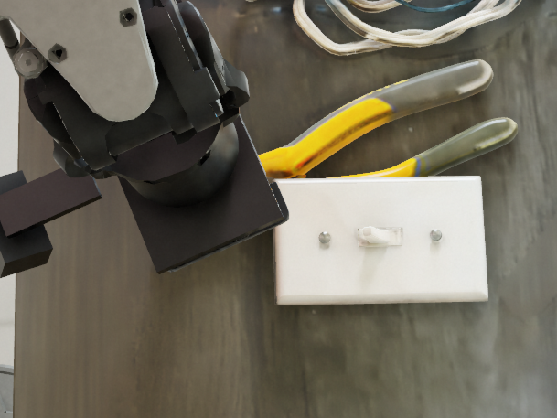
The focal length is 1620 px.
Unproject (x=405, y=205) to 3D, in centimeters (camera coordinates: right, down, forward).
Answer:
(6.9, -0.2, 88.3)

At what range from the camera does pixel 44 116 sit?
643mm

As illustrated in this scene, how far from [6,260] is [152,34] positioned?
181 mm

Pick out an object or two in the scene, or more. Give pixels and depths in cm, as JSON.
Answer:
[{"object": "white toggle switch", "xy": [392, 237], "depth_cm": 87.7}, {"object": "white switch cover plate", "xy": [317, 262], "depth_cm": 87.3}]

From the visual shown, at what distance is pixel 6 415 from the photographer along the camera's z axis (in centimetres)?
135.1

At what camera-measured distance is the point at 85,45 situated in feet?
2.003

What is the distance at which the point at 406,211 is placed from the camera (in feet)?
2.893

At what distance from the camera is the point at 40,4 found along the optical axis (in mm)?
608

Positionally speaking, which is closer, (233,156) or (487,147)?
(233,156)

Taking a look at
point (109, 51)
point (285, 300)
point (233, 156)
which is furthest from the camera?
point (285, 300)

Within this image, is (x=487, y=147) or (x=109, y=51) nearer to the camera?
(x=109, y=51)

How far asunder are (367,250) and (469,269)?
0.185 feet

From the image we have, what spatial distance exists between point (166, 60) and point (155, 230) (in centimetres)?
15.8

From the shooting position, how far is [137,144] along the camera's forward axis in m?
0.655

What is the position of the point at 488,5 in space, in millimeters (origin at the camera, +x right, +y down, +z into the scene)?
(120, -116, 925)

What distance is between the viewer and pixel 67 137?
25.62 inches

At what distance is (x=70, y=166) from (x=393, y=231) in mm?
247

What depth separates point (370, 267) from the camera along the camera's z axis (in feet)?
2.864
